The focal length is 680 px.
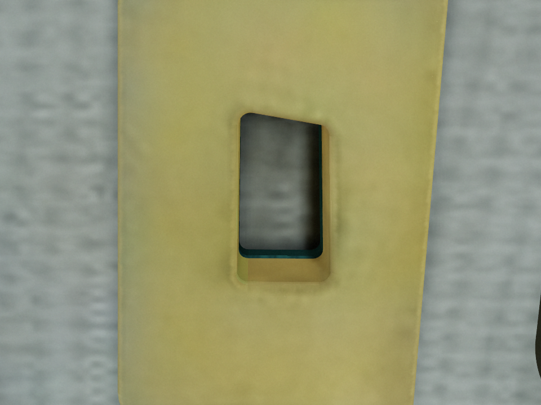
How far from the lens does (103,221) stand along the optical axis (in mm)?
182

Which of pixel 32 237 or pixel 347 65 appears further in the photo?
pixel 32 237

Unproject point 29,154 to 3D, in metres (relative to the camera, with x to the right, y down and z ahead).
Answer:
(-0.064, -0.013, 0.177)

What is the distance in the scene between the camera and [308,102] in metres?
0.146

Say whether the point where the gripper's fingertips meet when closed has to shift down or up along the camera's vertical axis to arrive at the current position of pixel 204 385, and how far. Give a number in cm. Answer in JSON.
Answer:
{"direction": "down", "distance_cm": 3.2}

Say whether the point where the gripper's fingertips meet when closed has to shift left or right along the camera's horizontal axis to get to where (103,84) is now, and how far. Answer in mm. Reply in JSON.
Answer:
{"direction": "left", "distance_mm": 38}

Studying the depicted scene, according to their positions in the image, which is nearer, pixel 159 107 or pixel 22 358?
pixel 159 107

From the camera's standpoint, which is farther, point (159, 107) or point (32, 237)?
point (32, 237)

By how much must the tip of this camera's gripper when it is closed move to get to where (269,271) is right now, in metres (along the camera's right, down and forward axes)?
(0.005, 0.005, 0.067)

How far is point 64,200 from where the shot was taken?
180 mm

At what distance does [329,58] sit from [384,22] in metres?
0.013

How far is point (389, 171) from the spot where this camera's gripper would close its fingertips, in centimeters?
6.3

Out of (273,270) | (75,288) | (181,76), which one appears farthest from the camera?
(75,288)

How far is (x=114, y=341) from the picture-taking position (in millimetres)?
190

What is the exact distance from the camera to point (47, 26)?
0.170m

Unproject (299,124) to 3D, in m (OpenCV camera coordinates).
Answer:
(0.008, -0.021, 0.177)

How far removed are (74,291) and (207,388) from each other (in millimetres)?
50

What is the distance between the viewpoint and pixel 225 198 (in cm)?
15.1

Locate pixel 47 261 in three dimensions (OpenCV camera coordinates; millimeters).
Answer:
(-61, 16, 184)

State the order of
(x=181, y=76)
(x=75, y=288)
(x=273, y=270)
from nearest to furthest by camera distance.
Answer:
(x=181, y=76) → (x=273, y=270) → (x=75, y=288)

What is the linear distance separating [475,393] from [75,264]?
0.120 meters

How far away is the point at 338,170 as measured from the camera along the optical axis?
15.0 centimetres

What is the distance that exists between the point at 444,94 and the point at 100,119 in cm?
8.9

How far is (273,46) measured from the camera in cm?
14.3

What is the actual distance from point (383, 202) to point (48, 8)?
9.6cm

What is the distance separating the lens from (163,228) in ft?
0.499
